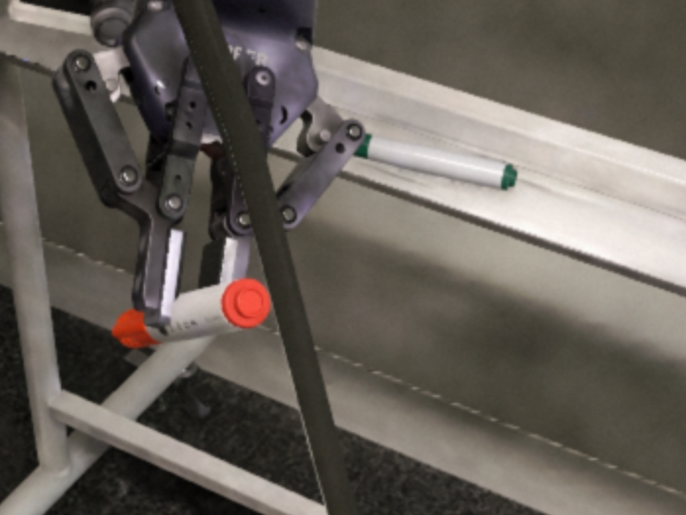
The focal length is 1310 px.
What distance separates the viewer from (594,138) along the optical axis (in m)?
0.823

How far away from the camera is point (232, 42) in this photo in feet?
1.733

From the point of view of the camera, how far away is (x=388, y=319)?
4.662 feet

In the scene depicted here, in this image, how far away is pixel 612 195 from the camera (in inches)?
32.28

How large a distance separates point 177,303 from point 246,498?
0.741 metres

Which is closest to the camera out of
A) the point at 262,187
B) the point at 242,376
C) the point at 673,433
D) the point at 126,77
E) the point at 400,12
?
the point at 262,187

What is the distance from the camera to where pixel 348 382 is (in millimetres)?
1504

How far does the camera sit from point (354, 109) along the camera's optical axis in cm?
88.2

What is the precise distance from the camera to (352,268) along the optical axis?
1402 millimetres

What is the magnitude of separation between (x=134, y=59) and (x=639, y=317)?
0.837 metres

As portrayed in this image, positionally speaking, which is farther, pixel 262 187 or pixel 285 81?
pixel 285 81

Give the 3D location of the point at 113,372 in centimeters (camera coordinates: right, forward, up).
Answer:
(-28.1, 161.5, -14.0)

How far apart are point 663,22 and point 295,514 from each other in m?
0.535

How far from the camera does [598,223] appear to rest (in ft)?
2.624

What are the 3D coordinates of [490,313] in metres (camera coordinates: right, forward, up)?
(0.151, 1.343, -0.057)

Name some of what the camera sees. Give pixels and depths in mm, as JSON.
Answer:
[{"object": "white marker", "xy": [238, 297], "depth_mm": 448}]

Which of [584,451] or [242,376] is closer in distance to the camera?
[584,451]

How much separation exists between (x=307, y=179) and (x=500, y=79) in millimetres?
672
